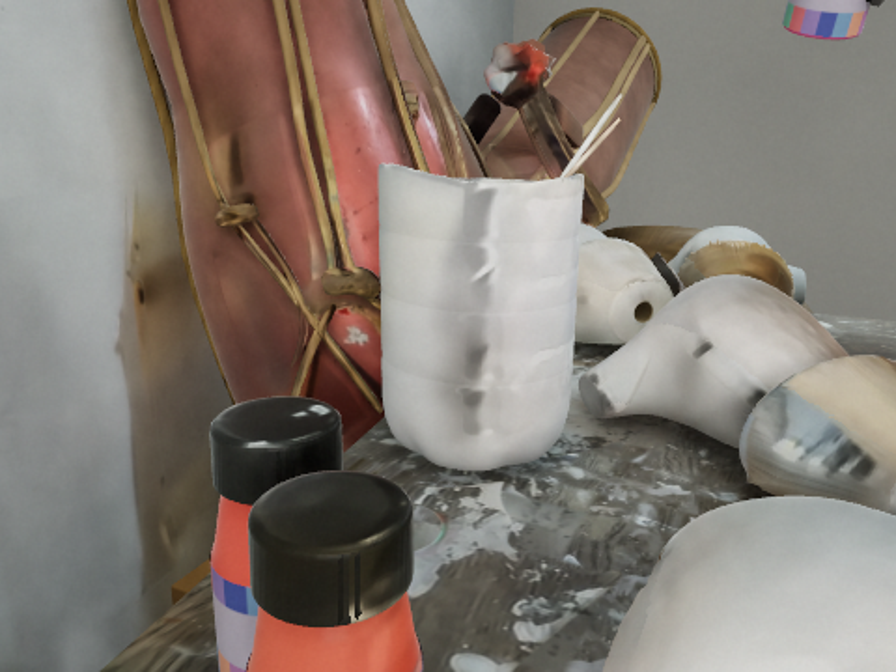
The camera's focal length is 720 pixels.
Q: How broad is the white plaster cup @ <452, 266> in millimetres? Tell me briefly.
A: A grasp on the white plaster cup @ <452, 266> requires a jaw opening of about 92 mm.
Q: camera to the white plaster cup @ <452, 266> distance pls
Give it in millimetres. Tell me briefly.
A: Looking through the camera, the white plaster cup @ <452, 266> is about 310 mm away.
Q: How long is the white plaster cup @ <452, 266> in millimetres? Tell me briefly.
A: The true length of the white plaster cup @ <452, 266>, not its pixel size, is 135 mm.
